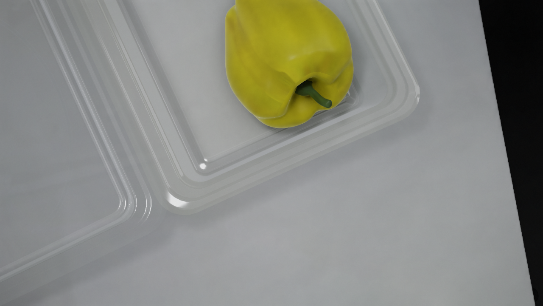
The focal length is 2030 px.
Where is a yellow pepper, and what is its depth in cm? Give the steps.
Pixel: (261, 86)
Endpoints: (225, 63), (353, 63)
Span in the image = 353 - 225 = 128 px
Real span ~ 8.0 cm
Distance = focal length * real span / span in the image = 2030 * 8.0 / 128 = 126.9 cm
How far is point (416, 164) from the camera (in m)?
1.300
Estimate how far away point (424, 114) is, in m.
1.306
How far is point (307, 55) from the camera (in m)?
1.230
